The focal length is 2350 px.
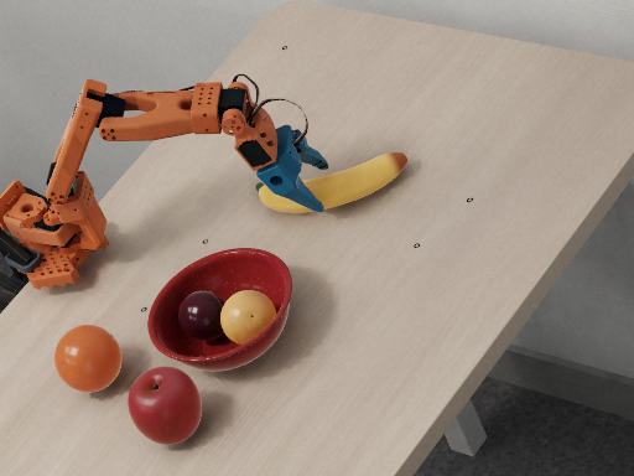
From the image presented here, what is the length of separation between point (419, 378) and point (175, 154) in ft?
1.801

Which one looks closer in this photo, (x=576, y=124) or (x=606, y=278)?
(x=576, y=124)

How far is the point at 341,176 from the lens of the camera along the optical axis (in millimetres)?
2605

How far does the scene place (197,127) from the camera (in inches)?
98.67

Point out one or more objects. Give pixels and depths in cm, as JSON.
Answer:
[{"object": "red apple", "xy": [173, 404], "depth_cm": 239.4}, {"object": "orange fruit", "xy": [79, 370], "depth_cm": 249.4}, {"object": "plum", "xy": [197, 324], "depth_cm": 249.8}, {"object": "yellow banana", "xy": [373, 179], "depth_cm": 260.2}]

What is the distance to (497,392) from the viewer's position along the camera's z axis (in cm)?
338.6

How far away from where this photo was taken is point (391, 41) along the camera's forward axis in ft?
9.227

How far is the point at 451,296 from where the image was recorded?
2459 millimetres

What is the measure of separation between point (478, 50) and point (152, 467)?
66.1 cm

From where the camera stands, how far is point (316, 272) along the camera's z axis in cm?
256.0

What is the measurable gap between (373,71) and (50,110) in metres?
0.993

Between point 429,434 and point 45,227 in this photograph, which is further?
point 45,227

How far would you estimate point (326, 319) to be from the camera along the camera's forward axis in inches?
98.43

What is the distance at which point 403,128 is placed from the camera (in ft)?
8.816

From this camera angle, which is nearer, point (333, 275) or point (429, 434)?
point (429, 434)

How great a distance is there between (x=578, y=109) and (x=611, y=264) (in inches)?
18.58

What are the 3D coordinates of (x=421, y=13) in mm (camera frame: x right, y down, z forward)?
(128, -276, 2879)

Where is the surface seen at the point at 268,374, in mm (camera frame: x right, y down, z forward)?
(-51, 144, 2469)
